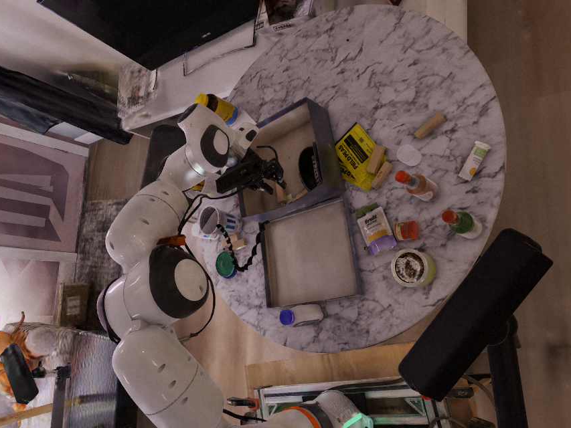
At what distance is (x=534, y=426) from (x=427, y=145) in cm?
109.8

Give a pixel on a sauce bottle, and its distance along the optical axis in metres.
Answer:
(419, 187), 0.925 metres

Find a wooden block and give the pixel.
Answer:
[434, 120]

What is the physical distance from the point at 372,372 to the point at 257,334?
1.328 meters

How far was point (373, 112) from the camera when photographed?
1.147m

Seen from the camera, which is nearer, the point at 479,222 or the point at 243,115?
the point at 479,222

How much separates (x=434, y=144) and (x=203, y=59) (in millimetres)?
1288

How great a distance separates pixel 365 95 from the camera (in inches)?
46.12

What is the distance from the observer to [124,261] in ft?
2.191

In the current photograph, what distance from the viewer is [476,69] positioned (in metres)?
0.997

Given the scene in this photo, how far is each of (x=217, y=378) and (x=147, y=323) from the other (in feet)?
6.201

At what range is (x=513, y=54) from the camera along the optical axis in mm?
1664

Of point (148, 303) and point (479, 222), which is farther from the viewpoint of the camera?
point (479, 222)

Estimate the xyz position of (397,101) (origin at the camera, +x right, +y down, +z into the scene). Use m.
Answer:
(0.300, -0.302, 1.108)

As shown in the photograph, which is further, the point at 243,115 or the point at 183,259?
the point at 243,115

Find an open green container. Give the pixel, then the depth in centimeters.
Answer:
(418, 262), 95.9 centimeters

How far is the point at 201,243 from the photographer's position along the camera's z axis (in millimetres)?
1500

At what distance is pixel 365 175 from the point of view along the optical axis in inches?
44.27

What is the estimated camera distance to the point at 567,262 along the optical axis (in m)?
1.449

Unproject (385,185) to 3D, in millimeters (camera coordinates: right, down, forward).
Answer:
(264, -75, 1090)
